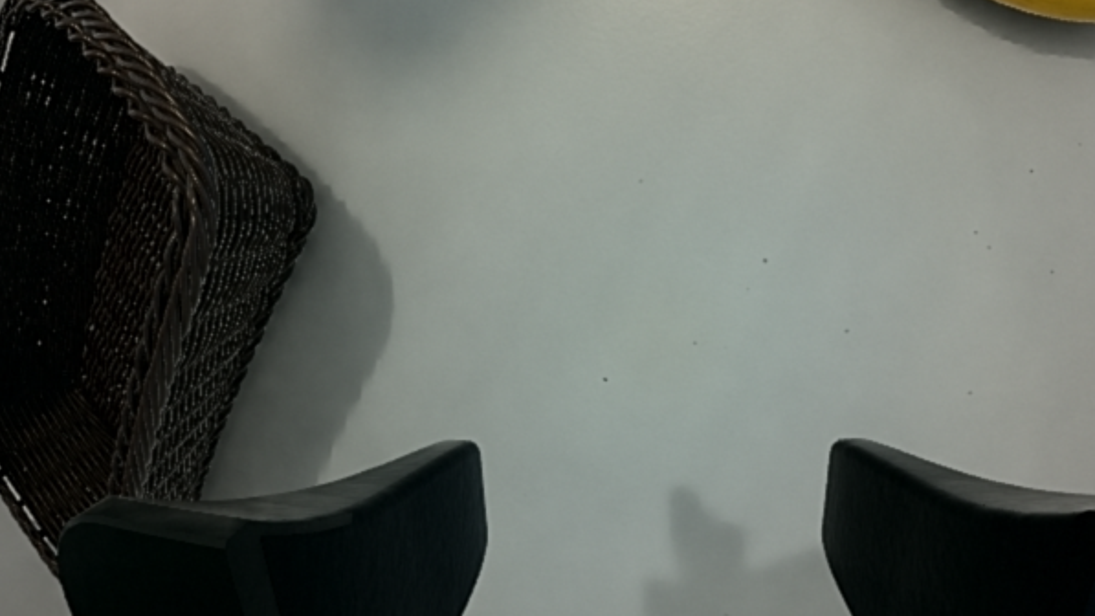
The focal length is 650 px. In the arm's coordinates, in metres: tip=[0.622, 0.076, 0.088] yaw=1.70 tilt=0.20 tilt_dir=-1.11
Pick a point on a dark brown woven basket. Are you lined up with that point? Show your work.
Dark brown woven basket: pixel (232, 255)
Going straight down, the gripper lands at: (715, 329)
Offset right in the picture ≈ -0.161 m
Offset up in the picture ≈ 0.034 m
Picture right, in the arm's axes = (cos(yaw), sin(yaw)) = (cos(1.70), sin(1.70)) = (-0.129, 0.992)
Picture up, in the arm's axes = (-sin(yaw), cos(yaw)) = (-0.992, -0.129)
Move = offset right * picture right + offset up * picture up = -0.161 * (-0.129, 0.992) + 0.034 * (-0.992, -0.129) = (-0.013, -0.164) m
New position = tip + move = (0.622, 0.076) + (-0.013, -0.164) = (0.609, -0.088) m
Length of the move = sqrt((-0.013)^2 + (-0.164)^2) = 0.165 m
Lined up (within 0.02 m)? 0.165 >= 0.02, so no
